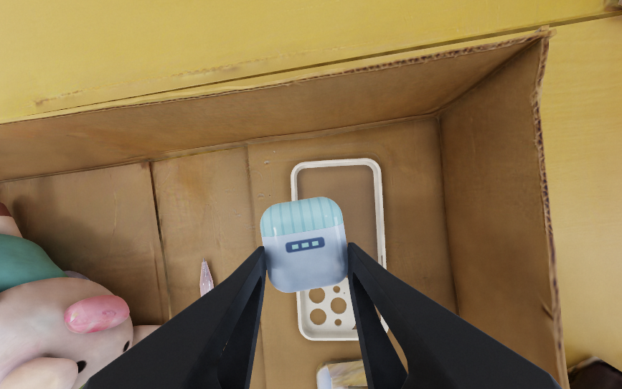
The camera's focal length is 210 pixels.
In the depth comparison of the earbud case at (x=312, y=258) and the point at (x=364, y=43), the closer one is the earbud case at (x=312, y=258).
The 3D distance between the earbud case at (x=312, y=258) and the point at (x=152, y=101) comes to 4.8 inches.
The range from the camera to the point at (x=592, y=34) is 7.6 inches.
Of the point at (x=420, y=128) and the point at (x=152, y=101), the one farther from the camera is the point at (x=420, y=128).
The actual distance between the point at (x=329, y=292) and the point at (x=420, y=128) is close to 6.4 inches.
